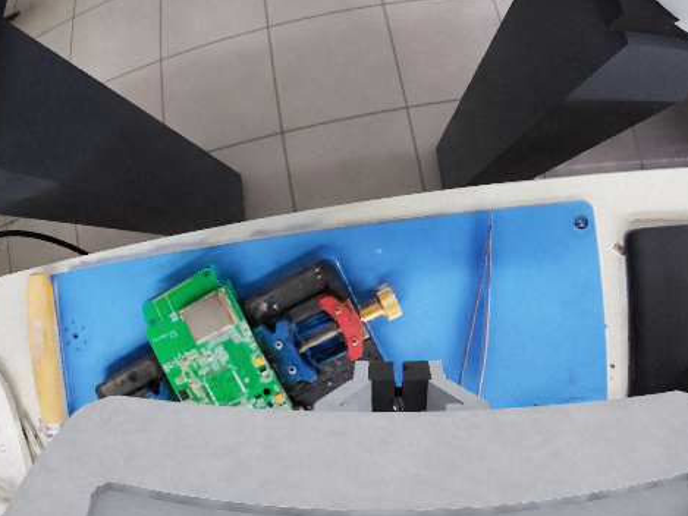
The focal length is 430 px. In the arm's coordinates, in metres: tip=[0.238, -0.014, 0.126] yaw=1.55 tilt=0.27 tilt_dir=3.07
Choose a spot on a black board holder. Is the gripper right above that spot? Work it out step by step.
Black board holder: pixel (267, 310)
Going straight down, the gripper lands at: (392, 347)
Offset right in the image ~ -0.062 m
Offset up in the image ~ 0.021 m
Image right, in the arm's axes = (cos(yaw), sin(yaw)) = (cos(1.55), sin(1.55)) = (0.021, 1.000)
Image up, in the arm's axes = (-sin(yaw), cos(yaw)) = (-1.000, 0.021)
Move = offset right * image right + offset up * image up = -0.062 * (0.021, 1.000) + 0.021 * (-1.000, 0.021) = (-0.022, -0.062) m
Goal = tip + move = (0.238, -0.014) + (-0.022, -0.062) = (0.216, -0.076) m
Distance to move = sqrt((-0.022)**2 + (-0.062)**2) = 0.066 m
Lined up (within 0.02 m)? 0.066 >= 0.02, so no
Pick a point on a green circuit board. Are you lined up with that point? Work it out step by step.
Green circuit board: pixel (214, 356)
Going straight down, the gripper lands at: (392, 347)
Offset right in the image ~ -0.089 m
Offset up in the image ~ -0.002 m
Image right, in the arm's axes = (cos(yaw), sin(yaw)) = (cos(1.55), sin(1.55)) = (0.021, 1.000)
Image up, in the arm's axes = (-sin(yaw), cos(yaw)) = (-1.000, 0.021)
Move = offset right * image right + offset up * image up = -0.089 * (0.021, 1.000) + (-0.002) * (-1.000, 0.021) = (0.000, -0.089) m
Goal = tip + move = (0.238, -0.014) + (0.000, -0.089) = (0.238, -0.103) m
Distance to move = sqrt(0.000**2 + (-0.089)**2) = 0.089 m
Lined up (within 0.02 m)? 0.089 >= 0.02, so no
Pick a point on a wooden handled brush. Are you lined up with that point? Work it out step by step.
Wooden handled brush: pixel (49, 389)
Going straight down, the gripper lands at: (392, 347)
Offset right in the image ~ -0.205 m
Offset up in the image ~ -0.029 m
Image right, in the arm's axes = (cos(yaw), sin(yaw)) = (cos(1.55), sin(1.55)) = (0.021, 1.000)
Image up, in the arm's axes = (-sin(yaw), cos(yaw)) = (-1.000, 0.021)
Move = offset right * image right + offset up * image up = -0.205 * (0.021, 1.000) + (-0.029) * (-1.000, 0.021) = (0.025, -0.206) m
Goal = tip + move = (0.238, -0.014) + (0.025, -0.206) = (0.263, -0.220) m
Distance to move = sqrt(0.025**2 + (-0.206)**2) = 0.208 m
Lined up (within 0.02 m)? 0.208 >= 0.02, so no
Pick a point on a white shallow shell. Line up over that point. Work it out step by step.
White shallow shell: pixel (6, 444)
Going straight down, the gripper lands at: (392, 347)
Offset right in the image ~ -0.277 m
Offset up in the image ~ -0.084 m
Image right, in the arm's axes = (cos(yaw), sin(yaw)) = (cos(1.55), sin(1.55)) = (0.021, 1.000)
Image up, in the arm's axes = (-sin(yaw), cos(yaw)) = (-1.000, 0.021)
Move = offset right * image right + offset up * image up = -0.277 * (0.021, 1.000) + (-0.084) * (-1.000, 0.021) = (0.078, -0.279) m
Goal = tip + move = (0.238, -0.014) + (0.078, -0.279) = (0.316, -0.293) m
Distance to move = sqrt(0.078**2 + (-0.279)**2) = 0.290 m
Lined up before moving (within 0.02 m)? 0.290 >= 0.02, so no
